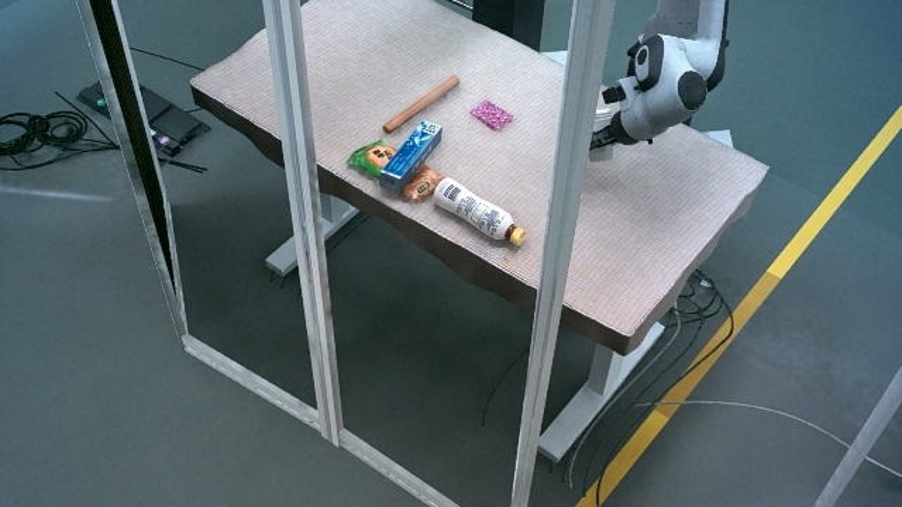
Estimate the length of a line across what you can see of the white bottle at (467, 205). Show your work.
Physical size ≈ 19.1 cm
Edge pixels: (437, 187), (512, 232)
Size in the image = √((512 - 437)² + (232 - 187)²) = 87 px
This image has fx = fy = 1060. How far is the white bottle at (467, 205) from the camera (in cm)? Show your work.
Depth = focal length × physical size / size in the image = 1060 × 19.1 / 87 = 232.7 cm
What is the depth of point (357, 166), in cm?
234.9
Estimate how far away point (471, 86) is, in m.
2.530
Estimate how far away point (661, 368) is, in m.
2.828
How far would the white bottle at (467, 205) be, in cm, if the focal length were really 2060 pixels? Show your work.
Depth = focal length × physical size / size in the image = 2060 × 19.1 / 87 = 452.3 cm
